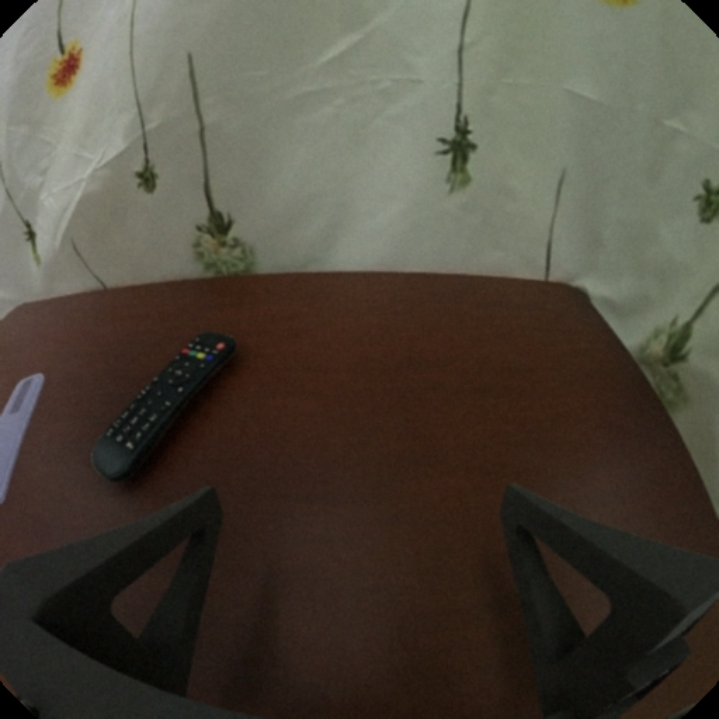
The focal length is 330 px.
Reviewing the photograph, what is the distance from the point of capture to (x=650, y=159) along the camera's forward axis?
0.570 feet

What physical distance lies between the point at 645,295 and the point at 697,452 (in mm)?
164

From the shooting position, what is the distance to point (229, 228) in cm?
33.5

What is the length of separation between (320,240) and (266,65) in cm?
19.9

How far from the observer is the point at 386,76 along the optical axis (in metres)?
0.223

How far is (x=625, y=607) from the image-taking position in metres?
0.037

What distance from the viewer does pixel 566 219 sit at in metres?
0.287

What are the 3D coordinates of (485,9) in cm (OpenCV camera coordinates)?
(10.7, -29.9, 15.4)

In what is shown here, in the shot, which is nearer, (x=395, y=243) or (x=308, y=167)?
(x=308, y=167)

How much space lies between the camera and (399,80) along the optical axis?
225mm

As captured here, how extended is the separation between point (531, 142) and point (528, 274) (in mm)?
159

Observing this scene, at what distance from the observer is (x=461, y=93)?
21.9 centimetres

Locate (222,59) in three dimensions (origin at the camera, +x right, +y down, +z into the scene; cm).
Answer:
(-11.7, -25.7, 18.5)

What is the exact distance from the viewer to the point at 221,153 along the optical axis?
0.261 meters

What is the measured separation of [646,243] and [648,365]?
0.405ft

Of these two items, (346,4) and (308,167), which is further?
(308,167)

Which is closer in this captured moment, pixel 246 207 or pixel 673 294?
pixel 673 294
